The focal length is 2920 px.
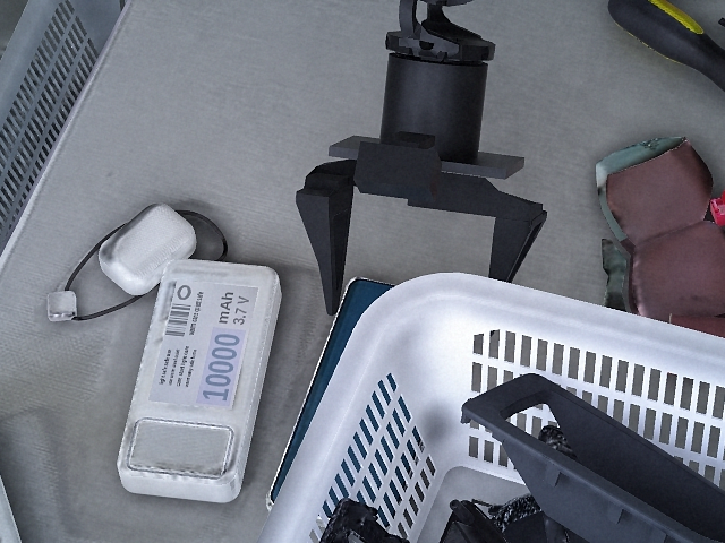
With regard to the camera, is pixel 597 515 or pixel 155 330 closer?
pixel 597 515

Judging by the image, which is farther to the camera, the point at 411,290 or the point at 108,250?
the point at 108,250

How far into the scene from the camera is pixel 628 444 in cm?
155.8

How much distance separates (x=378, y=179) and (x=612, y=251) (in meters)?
0.23

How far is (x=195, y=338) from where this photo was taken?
1702mm

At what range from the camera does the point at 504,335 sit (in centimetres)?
157.9

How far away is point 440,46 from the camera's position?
63.76 inches

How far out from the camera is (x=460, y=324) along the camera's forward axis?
1585 mm

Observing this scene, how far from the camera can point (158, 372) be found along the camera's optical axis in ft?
5.55

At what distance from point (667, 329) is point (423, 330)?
0.441 feet

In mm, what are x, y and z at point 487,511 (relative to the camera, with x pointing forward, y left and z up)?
(1643, -71, -136)

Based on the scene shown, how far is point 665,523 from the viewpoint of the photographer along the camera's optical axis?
1484 mm

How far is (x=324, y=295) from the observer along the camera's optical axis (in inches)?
66.11

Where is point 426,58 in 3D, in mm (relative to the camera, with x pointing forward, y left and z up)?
(1635, -36, 120)

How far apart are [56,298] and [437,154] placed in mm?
293

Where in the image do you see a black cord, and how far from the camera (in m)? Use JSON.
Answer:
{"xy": [65, 306], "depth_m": 1.743}

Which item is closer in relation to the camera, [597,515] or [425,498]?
[597,515]

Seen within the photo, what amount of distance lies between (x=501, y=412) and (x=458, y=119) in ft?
0.62

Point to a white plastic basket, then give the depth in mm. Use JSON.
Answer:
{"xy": [429, 325], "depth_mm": 1585}

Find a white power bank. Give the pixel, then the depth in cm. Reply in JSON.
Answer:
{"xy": [213, 398], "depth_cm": 167.8}
